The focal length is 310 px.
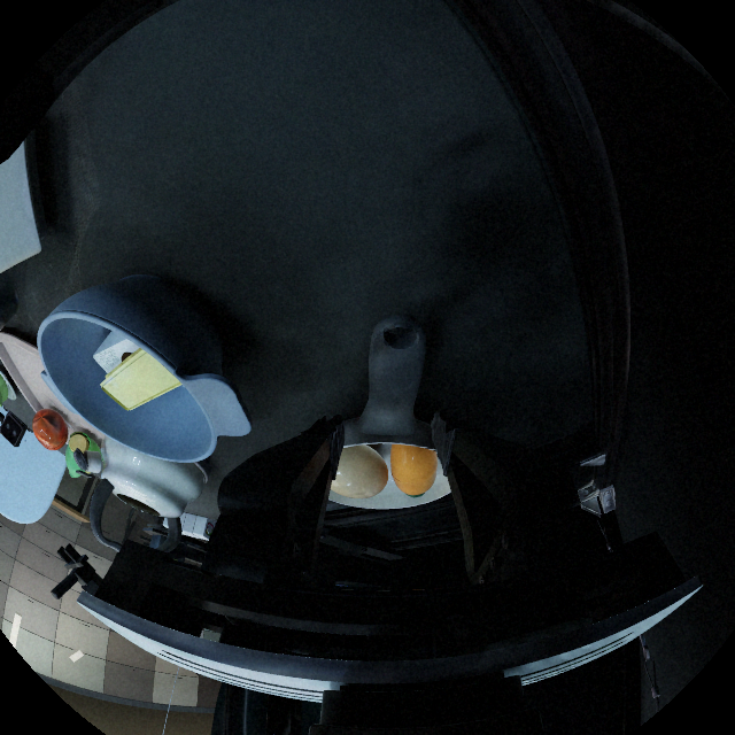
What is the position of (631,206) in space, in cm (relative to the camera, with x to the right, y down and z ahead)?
(10.8, -6.6, 8.2)

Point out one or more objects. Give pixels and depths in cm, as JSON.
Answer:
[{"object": "kettle", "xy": [140, 476], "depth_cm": 21.1}, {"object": "tomato", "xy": [54, 439], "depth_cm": 22.3}, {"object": "blue pot", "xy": [167, 435], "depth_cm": 17.7}]

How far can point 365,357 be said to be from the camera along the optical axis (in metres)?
0.173

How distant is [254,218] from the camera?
0.116 metres

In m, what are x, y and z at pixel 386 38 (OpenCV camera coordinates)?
(0.007, -0.113, 0.064)

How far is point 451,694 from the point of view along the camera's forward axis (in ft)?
0.076

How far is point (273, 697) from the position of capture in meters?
0.202

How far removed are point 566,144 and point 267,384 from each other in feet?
0.653

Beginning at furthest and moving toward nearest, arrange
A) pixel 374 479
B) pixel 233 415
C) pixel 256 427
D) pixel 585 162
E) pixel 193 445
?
pixel 256 427
pixel 374 479
pixel 193 445
pixel 233 415
pixel 585 162

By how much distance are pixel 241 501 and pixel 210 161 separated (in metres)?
0.125

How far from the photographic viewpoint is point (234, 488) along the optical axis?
0.071 metres

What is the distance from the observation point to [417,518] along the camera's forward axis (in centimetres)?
38.4

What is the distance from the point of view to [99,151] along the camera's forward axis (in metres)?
0.080

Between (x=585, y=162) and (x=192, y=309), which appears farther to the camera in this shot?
(x=192, y=309)

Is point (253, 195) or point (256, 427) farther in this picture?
point (256, 427)

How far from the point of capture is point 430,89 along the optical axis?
7.8 centimetres

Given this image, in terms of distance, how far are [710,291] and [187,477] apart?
356mm

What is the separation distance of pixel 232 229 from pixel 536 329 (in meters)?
0.162
